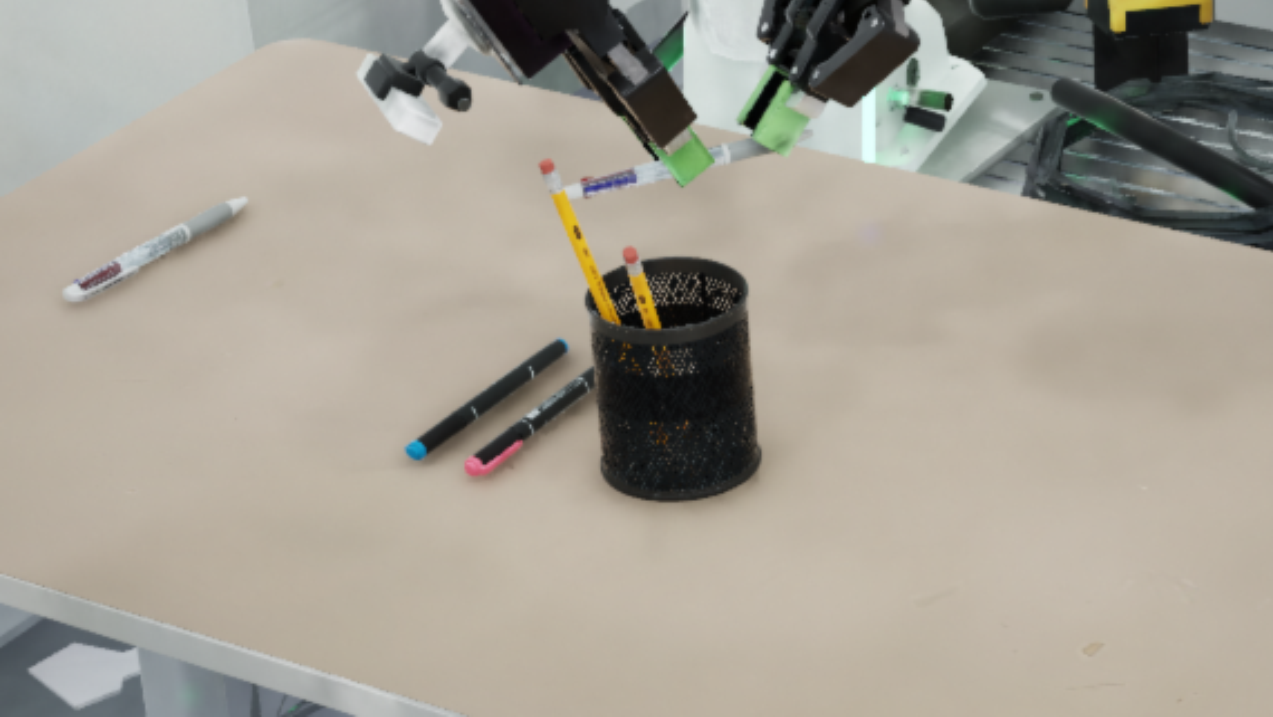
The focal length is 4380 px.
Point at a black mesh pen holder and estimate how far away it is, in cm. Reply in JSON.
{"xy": [709, 392], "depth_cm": 218.8}
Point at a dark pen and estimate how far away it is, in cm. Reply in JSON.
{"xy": [537, 360], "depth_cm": 233.7}
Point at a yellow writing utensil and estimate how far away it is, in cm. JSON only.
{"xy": [601, 304], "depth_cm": 219.2}
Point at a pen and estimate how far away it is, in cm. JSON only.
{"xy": [77, 289], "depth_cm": 246.2}
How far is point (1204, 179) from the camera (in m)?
2.76
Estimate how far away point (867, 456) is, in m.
2.24
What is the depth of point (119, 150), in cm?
264.7
